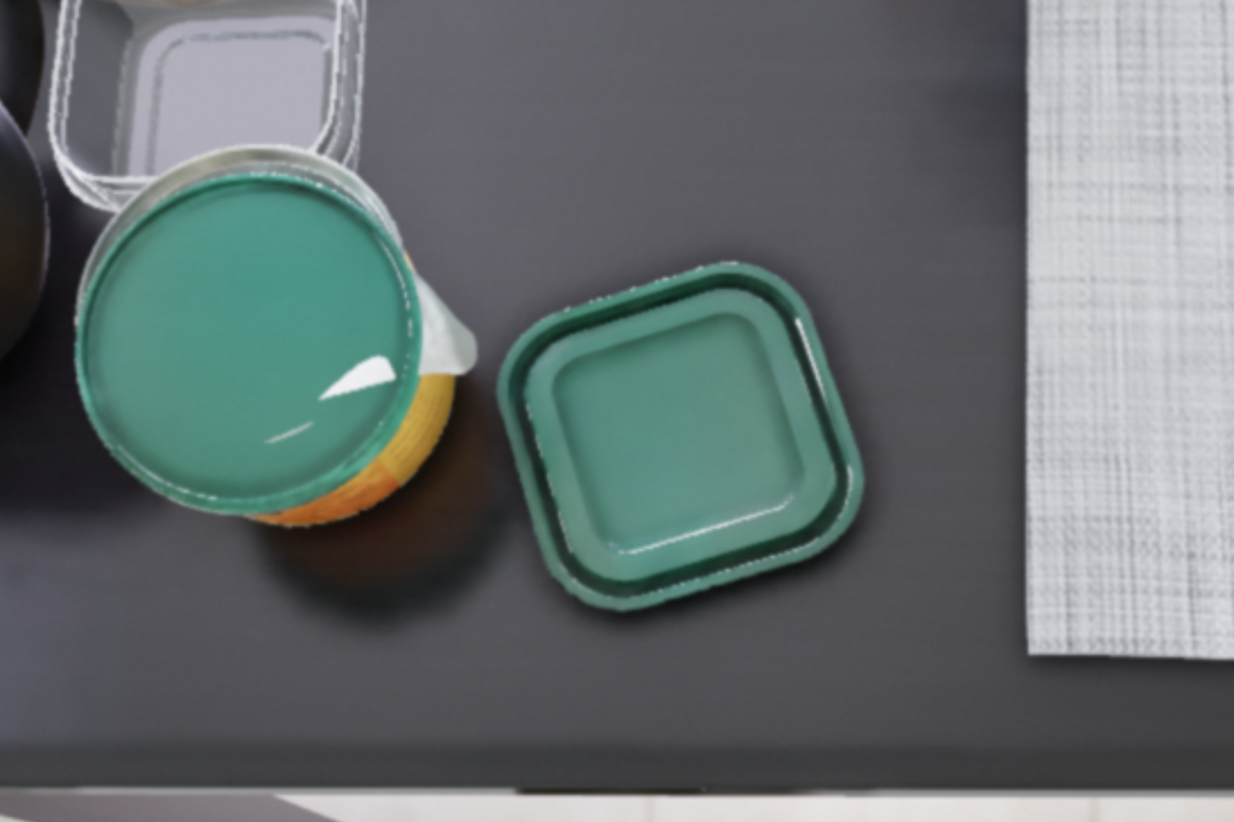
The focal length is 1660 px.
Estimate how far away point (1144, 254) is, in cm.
46.6
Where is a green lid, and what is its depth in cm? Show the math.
Position in the image: (737, 473)
Edges: (522, 485), (836, 387)
Span in the image = sqrt((836 - 522)**2 + (485 - 387)**2) = 329 px
True span ~ 9.1 cm
Depth = focal length * true span / span in the image = 1660 * 9.1 / 329 = 45.9 cm
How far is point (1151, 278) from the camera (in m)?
0.464
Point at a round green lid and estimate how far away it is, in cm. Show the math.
Position in the image: (193, 292)
Edges: (74, 344), (422, 344)
Span in the image = 422 - 74 = 348 px
True span ~ 8.8 cm
Depth = focal length * true span / span in the image = 1660 * 8.8 / 348 = 42.0 cm
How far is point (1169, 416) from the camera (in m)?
0.453
